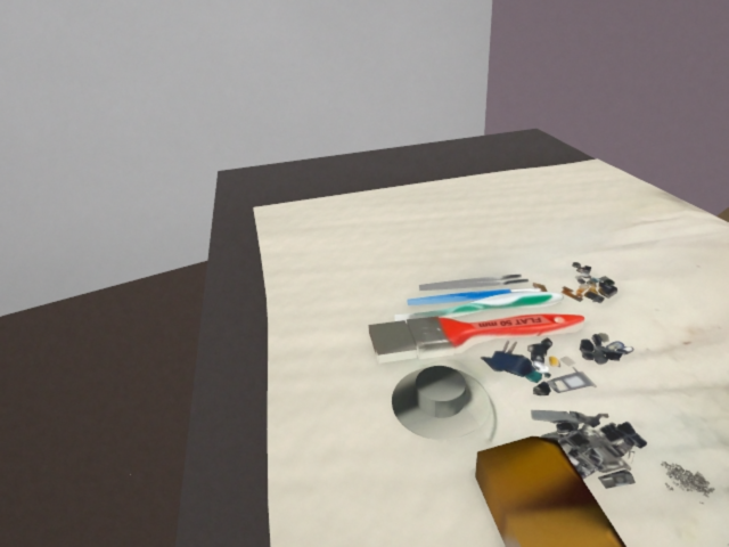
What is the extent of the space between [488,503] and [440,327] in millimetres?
179

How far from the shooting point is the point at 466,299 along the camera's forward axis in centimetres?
53.5

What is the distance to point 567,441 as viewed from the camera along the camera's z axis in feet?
1.231

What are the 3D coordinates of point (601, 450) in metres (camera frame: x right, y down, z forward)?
(0.174, 0.130, 0.366)

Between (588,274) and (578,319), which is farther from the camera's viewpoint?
(588,274)

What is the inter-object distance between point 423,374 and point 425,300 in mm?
129

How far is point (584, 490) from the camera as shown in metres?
0.313

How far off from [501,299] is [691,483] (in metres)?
0.230

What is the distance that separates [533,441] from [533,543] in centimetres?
7.4

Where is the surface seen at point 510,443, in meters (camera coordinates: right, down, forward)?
(0.102, 0.119, 0.347)

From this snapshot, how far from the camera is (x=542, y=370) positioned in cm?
44.1

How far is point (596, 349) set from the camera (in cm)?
45.9

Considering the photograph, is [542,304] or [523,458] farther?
[542,304]

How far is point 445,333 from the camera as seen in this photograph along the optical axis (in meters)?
0.475

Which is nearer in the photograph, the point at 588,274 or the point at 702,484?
the point at 702,484

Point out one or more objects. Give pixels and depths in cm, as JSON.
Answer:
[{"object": "round grey disc", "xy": [439, 410], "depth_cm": 39.8}, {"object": "grey tweezers", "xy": [453, 285], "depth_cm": 56.0}, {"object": "red paint brush", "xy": [452, 341], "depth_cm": 46.6}]

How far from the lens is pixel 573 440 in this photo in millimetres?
373

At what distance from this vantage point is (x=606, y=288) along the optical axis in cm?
53.6
